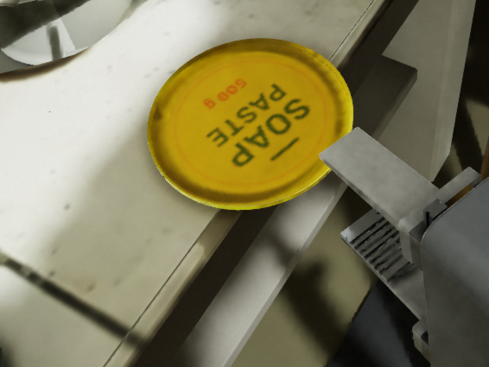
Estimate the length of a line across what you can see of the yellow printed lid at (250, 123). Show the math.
Actual size ≈ 12.7 cm
Edge pixels: (152, 156), (349, 91)
Apparent size = √((349 - 152)² + (156 - 91)²) = 207 px
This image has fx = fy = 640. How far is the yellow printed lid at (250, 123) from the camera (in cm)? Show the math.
Depth = focal length · actual size / apparent size = 640 · 12.7 / 207 = 39.3 cm
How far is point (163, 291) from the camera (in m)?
0.345
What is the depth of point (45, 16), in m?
0.604
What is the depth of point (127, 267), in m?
0.353
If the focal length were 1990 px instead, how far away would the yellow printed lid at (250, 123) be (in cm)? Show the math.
Depth = focal length · actual size / apparent size = 1990 · 12.7 / 207 = 122.1 cm
